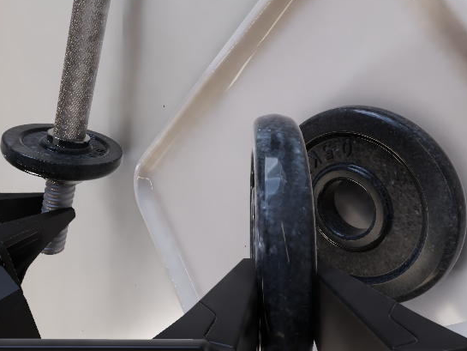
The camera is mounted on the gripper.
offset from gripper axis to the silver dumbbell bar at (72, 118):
left 5.9 in / up 1.3 in
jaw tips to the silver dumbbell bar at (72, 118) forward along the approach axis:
7.6 in
